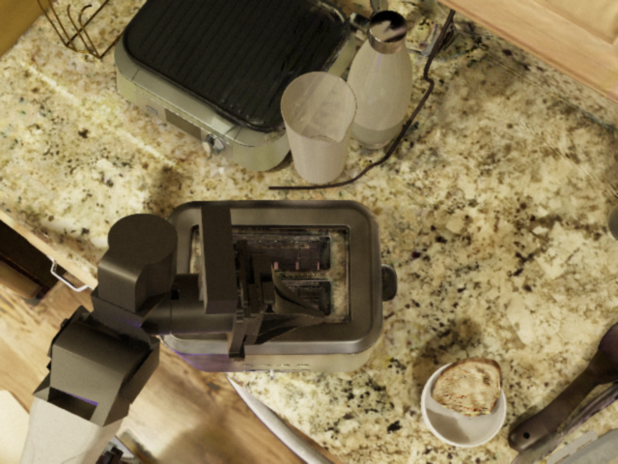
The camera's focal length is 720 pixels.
1. Determine whether point (18, 127) or the dark brown spoon at pixel (560, 412) is closer to the camera.
the dark brown spoon at pixel (560, 412)
2. Can you tell how far point (152, 189) is from the camera?
1079 mm
3. what's the real distance the dark brown spoon at pixel (560, 412) to point (515, 329)
124 mm
